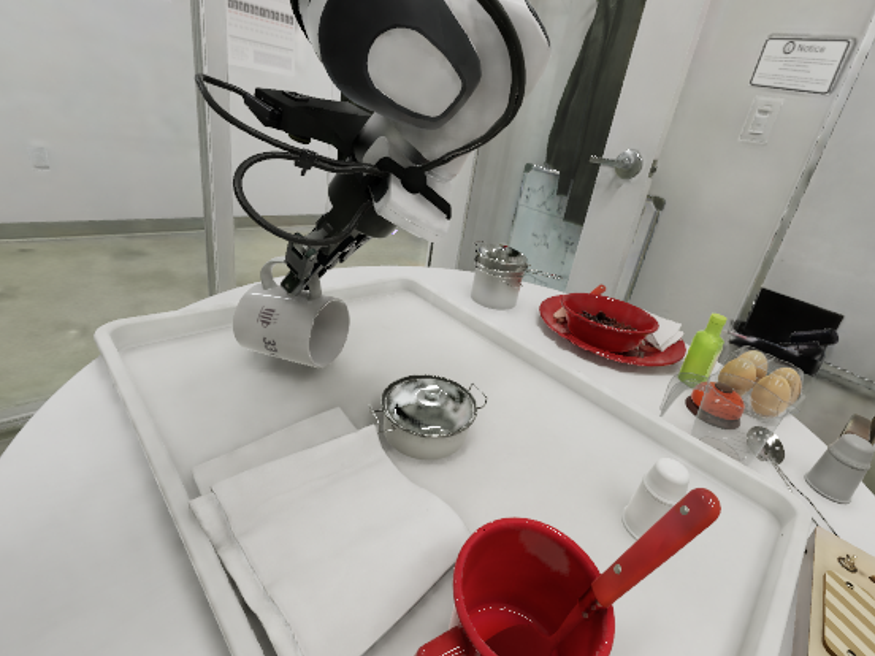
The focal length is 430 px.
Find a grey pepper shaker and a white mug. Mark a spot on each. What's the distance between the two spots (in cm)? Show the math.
Grey pepper shaker: pixel (850, 469), depth: about 46.8 cm
White mug: pixel (259, 325), depth: about 46.5 cm
Difference in the image plane: about 65.7 cm
Depth difference = 46.8 - 46.5 = 0.3 cm
Distance = sqrt(difference in the image plane^2 + depth difference^2) = sqrt(65.7^2 + 0.3^2) = 65.7 cm
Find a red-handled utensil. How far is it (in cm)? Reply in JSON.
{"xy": [688, 517], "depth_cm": 22.5}
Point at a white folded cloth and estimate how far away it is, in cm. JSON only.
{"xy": [317, 537], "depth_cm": 30.7}
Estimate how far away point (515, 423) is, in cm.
49.7
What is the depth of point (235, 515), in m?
0.30
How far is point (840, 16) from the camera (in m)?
1.08
